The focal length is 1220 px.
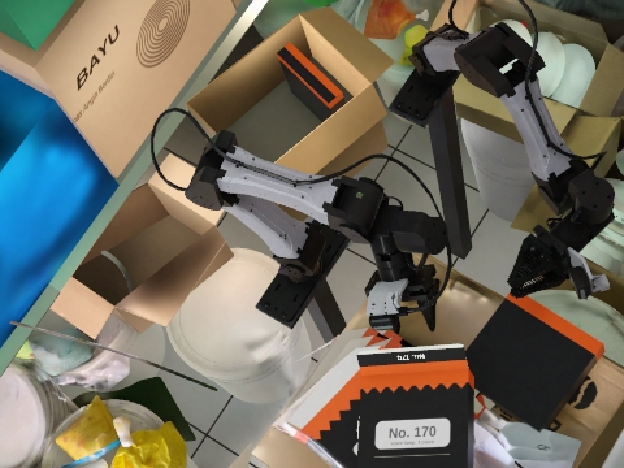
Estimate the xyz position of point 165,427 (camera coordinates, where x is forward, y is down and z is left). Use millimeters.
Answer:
(2708, 429, 325)

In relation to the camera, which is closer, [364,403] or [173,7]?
[364,403]

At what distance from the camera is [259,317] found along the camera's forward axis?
9.302ft

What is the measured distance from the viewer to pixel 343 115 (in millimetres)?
2626

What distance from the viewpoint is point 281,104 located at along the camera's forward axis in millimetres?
2872

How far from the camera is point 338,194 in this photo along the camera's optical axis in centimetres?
182.5

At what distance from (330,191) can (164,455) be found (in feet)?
3.52

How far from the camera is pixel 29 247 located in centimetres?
249.7

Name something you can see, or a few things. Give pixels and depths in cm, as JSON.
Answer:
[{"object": "black box", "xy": [521, 371], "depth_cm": 203.6}]

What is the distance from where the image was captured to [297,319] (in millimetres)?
2198

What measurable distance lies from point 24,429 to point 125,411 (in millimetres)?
246

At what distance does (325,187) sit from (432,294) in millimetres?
241

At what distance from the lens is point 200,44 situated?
274.3 centimetres

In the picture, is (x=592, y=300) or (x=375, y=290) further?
(x=592, y=300)

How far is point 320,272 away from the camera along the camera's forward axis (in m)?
2.21

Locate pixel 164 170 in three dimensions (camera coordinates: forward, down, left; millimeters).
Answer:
(2785, -144, 337)

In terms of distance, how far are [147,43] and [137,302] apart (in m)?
0.56

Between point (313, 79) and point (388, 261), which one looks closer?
point (388, 261)
